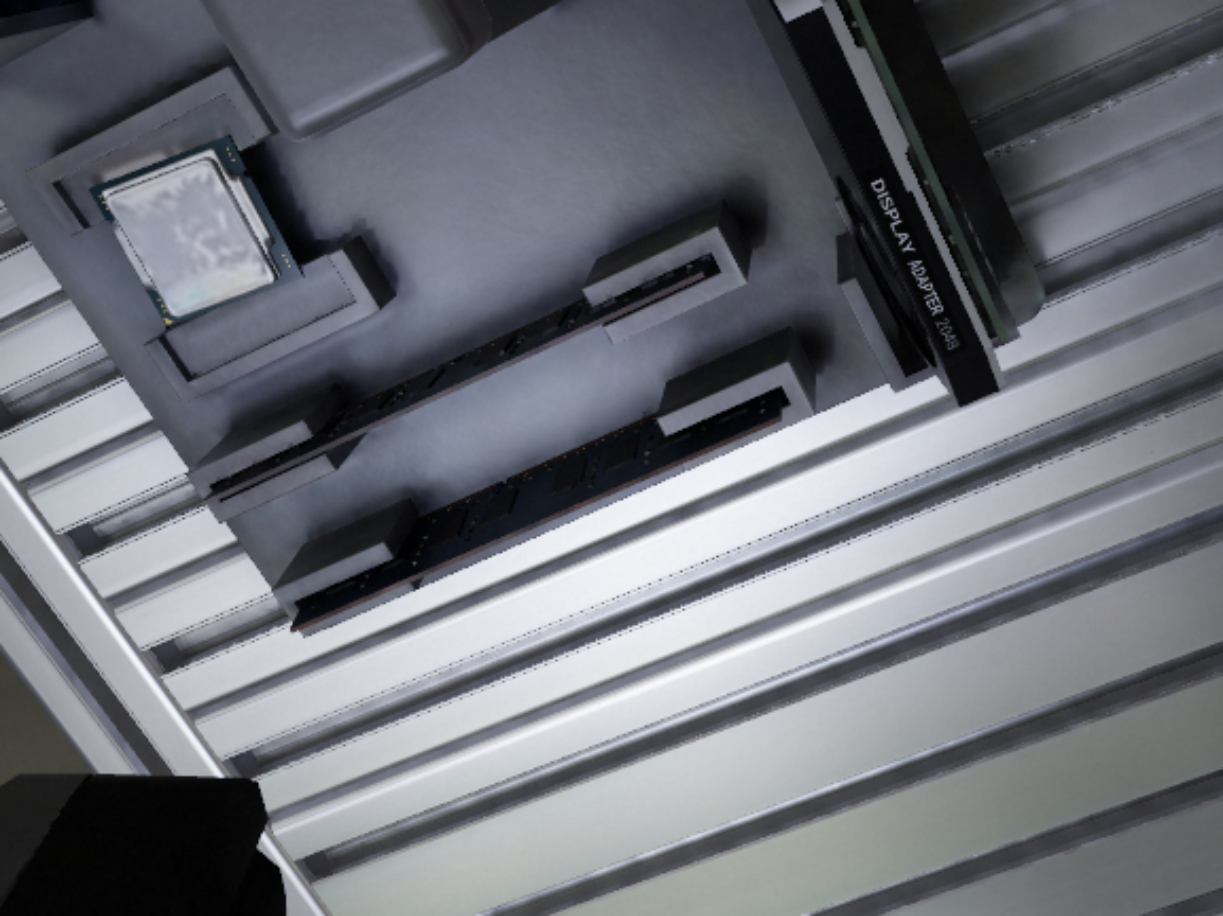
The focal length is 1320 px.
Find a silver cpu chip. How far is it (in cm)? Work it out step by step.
Location: (210, 240)
Endpoints: (159, 161), (233, 302)
Apparent size = sqrt((233 - 159)**2 + (302 - 161)**2) = 159 px
Real size ~ 3.7 cm
Depth = focal length * real size / apparent size = 1320 * 3.7 / 159 = 30.7 cm
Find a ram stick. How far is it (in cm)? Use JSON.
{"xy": [350, 418], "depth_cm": 31.4}
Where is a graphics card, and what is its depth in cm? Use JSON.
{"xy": [893, 236], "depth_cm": 23.8}
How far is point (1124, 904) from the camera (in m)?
0.39
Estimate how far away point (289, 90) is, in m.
0.17
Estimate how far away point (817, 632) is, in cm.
36.1
